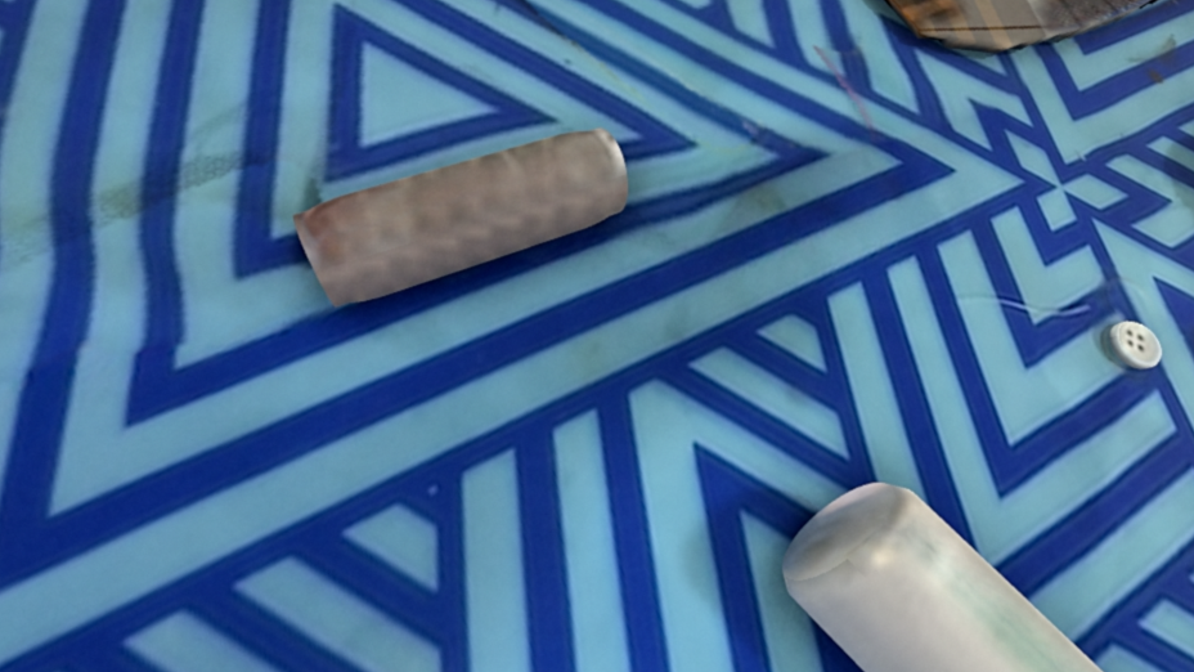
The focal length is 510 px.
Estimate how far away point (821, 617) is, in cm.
8.1
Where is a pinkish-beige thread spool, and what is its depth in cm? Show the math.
Position in the image: (432, 229)
Endpoints: (310, 263), (623, 158)
Size in pixels = √((623 − 310)² + (263 − 158)²) = 330 px
True size ≈ 6.0 cm
Depth = focal length × true size / size in pixels = 510 × 6.0 / 330 = 9.3 cm
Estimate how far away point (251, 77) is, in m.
0.116
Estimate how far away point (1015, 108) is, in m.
0.147
